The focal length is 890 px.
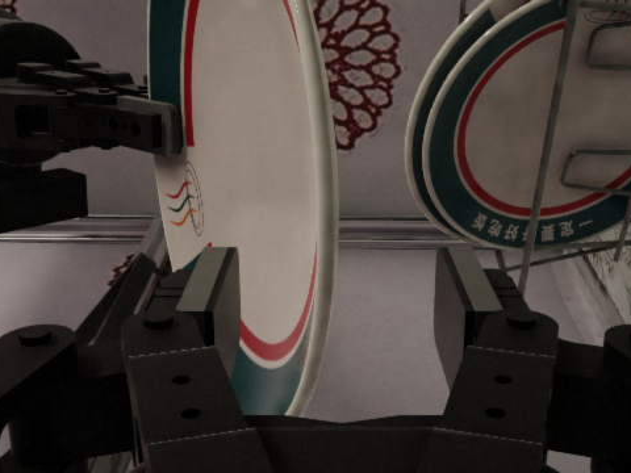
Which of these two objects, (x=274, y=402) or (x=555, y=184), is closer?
(x=274, y=402)

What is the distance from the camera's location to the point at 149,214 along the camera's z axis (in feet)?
3.151

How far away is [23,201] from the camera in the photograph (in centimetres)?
49.9

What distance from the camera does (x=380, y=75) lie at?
2.976 ft

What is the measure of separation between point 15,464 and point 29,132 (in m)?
0.286

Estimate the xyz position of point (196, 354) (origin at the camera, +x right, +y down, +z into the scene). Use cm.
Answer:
(-1.6, 1.6, 12.3)

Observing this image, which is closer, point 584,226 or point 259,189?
point 259,189

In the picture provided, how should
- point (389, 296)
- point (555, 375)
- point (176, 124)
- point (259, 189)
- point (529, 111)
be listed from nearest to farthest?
point (555, 375) < point (259, 189) < point (176, 124) < point (529, 111) < point (389, 296)

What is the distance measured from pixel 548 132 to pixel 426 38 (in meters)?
0.453

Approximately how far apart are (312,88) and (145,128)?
176mm

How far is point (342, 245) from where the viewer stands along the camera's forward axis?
3.095ft

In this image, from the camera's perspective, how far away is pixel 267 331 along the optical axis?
314mm

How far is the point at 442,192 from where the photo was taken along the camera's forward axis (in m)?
0.520

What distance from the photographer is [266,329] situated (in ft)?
1.035

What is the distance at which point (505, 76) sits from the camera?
0.490 meters

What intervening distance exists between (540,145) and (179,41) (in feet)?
0.825

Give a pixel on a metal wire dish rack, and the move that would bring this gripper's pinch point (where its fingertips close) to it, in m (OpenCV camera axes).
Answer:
[542,176], offset (0.118, -0.045, 0.293)

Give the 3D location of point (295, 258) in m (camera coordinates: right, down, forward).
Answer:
(-0.007, 0.007, 0.285)
